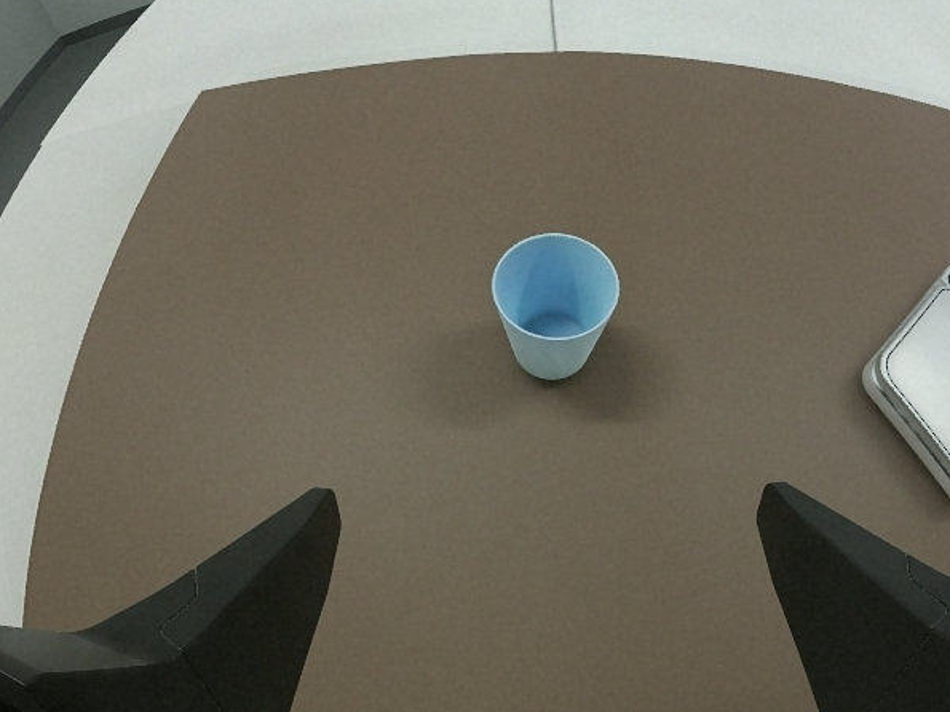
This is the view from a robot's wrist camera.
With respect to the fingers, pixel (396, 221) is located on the left.
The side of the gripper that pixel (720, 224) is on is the right.
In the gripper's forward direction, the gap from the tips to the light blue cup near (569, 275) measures 27.1 cm.
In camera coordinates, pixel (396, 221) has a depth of 45.5 cm.
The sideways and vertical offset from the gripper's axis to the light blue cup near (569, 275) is 2.6 cm to the right and 2.4 cm down.
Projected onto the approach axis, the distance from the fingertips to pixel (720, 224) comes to 37.0 cm.
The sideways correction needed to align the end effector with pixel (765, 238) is 21.0 cm to the right.
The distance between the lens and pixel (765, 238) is 44.3 cm.
